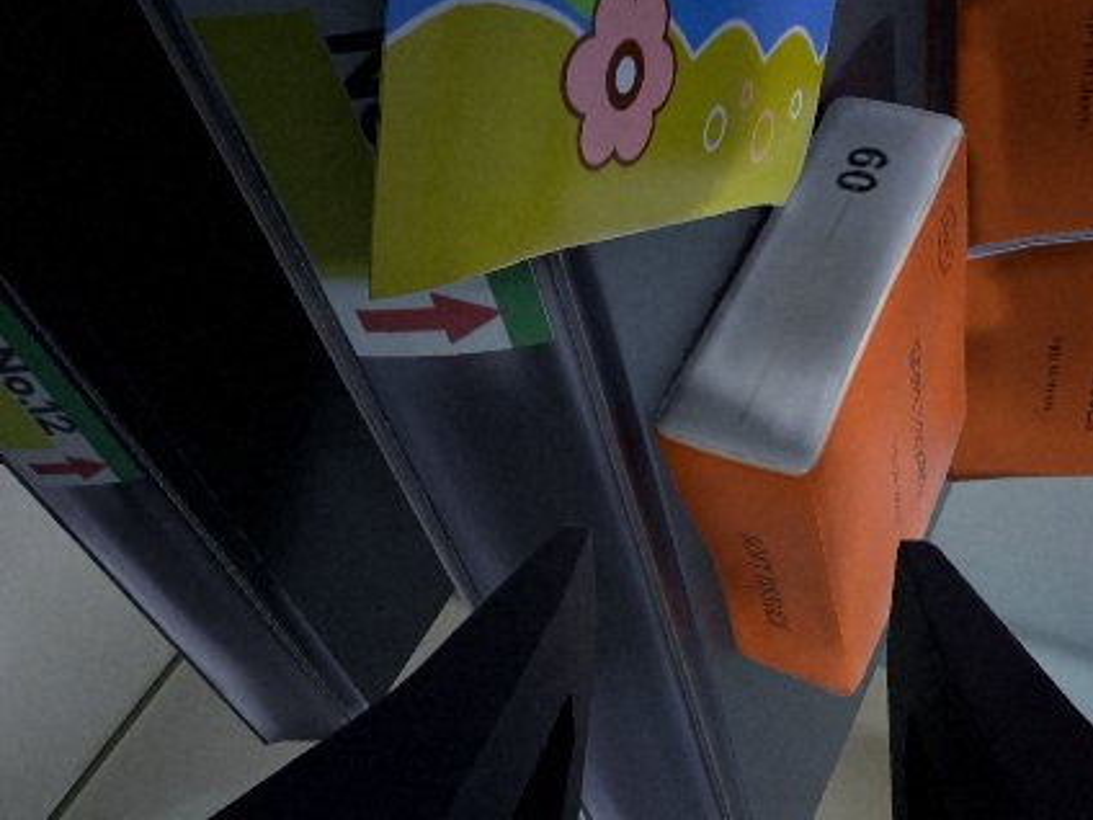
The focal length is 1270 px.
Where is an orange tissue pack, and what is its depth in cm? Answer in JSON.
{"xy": [813, 429], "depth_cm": 21.8}
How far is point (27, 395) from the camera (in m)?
0.33
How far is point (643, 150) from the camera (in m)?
0.17
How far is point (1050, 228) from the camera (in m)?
0.34
